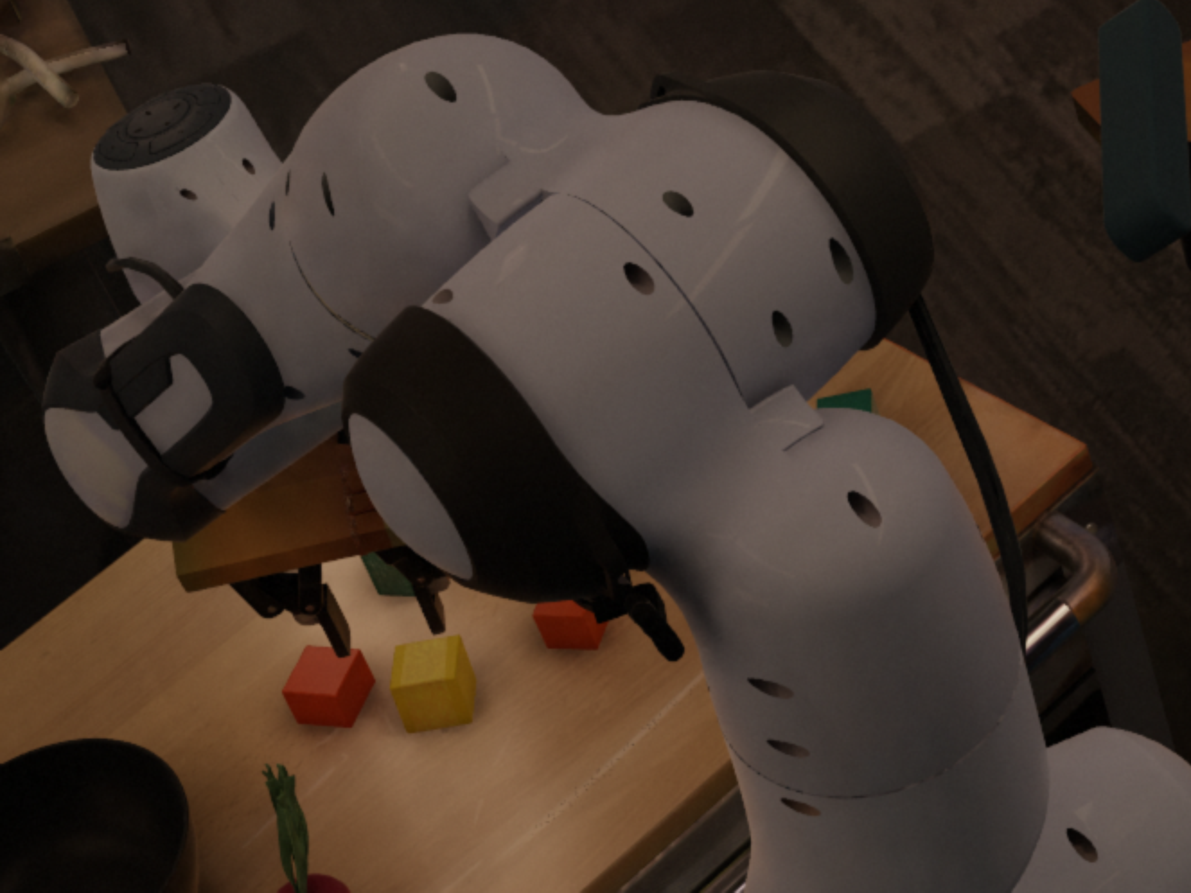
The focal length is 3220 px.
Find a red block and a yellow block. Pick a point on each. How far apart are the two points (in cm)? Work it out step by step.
Red block: at (317, 703), depth ≈ 180.8 cm
Yellow block: at (444, 672), depth ≈ 177.9 cm
Gap across the image ≈ 7.6 cm
Depth gap = 180.8 - 177.9 = 2.9 cm
Total distance = √(gap across the image² + depth gap²) = √(7.6² + 2.9²) = 8.1 cm
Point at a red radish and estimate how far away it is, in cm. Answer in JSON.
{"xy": [279, 795], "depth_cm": 164.4}
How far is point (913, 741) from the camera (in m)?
1.08
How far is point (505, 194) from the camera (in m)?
1.11
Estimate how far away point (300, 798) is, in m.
1.78
